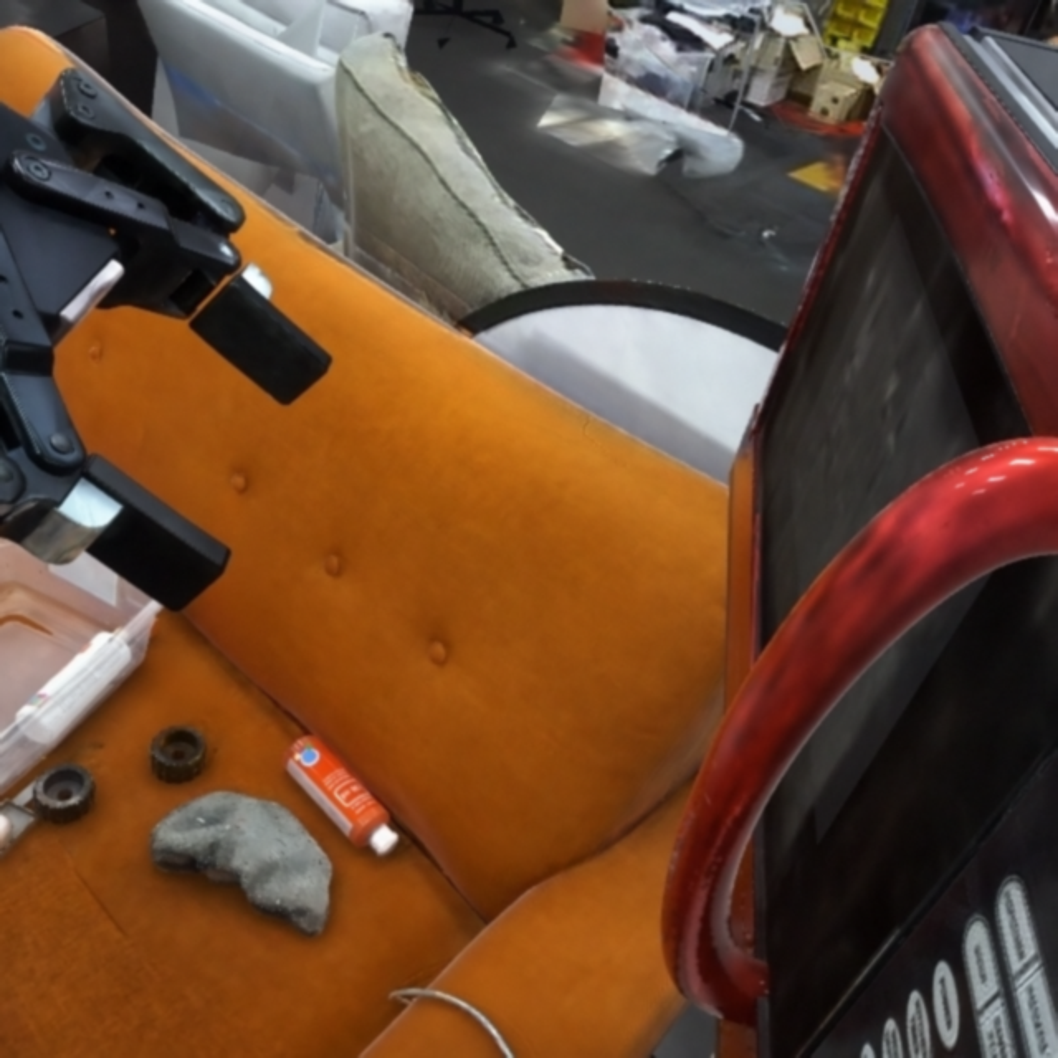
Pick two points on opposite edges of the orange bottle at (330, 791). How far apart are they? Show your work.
Actual span ≈ 4.8 cm
Endpoints: (318, 804), (351, 773)
Span in pixels = sqrt((351 - 318)^2 + (804 - 773)^2) = 45 px
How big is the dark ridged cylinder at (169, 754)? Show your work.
Actual span ≈ 6.1 cm
Endpoints: (148, 754), (206, 754)
Span in pixels = 206 - 148 = 58 px
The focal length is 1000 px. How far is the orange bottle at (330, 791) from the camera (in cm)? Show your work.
Distance = focal length * actual span / span in pixels = 1000 * 4.8 / 45 = 106.7 cm
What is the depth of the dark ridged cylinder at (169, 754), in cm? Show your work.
Distance = focal length * actual span / span in pixels = 1000 * 6.1 / 58 = 105.2 cm
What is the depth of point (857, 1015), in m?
0.241
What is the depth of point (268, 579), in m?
1.148
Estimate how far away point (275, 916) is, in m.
1.009
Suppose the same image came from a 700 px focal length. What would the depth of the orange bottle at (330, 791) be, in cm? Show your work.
Distance = focal length * actual span / span in pixels = 700 * 4.8 / 45 = 74.7 cm
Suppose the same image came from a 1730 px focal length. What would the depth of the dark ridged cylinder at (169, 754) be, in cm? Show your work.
Distance = focal length * actual span / span in pixels = 1730 * 6.1 / 58 = 181.9 cm
